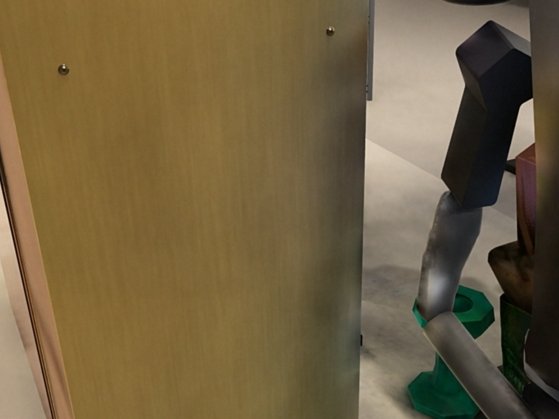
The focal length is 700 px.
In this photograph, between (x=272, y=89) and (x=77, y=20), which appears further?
(x=272, y=89)

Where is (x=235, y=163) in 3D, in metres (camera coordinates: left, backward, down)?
(0.048, -0.753, -0.050)

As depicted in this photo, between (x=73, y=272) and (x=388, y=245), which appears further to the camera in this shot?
(x=388, y=245)

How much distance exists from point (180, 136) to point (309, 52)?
16.6 centimetres

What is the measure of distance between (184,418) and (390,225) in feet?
4.059

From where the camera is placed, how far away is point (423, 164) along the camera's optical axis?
7.902 ft

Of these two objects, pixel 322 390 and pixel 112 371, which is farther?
pixel 322 390

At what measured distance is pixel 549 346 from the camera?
526 mm

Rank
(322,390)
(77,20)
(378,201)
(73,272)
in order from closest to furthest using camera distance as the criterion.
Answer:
(77,20) → (73,272) → (322,390) → (378,201)

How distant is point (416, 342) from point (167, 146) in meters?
0.941

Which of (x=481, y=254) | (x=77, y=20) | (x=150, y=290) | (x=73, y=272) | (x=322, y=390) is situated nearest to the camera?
(x=77, y=20)

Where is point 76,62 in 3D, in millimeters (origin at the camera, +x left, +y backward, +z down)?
(186, -635, -135)

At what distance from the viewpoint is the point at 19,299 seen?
1.186 m

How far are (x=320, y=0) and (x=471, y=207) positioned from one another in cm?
26.5

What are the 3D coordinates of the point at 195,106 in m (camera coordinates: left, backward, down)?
(0.085, -0.706, -0.105)

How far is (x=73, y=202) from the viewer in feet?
2.236

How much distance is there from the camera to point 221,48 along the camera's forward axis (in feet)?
2.286

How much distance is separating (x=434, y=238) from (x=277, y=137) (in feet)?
0.665

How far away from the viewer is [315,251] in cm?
85.1

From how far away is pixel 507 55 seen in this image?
2.021 ft

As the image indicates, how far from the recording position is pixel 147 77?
671 mm

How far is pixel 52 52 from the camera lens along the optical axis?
0.621 m

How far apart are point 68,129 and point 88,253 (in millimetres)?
133
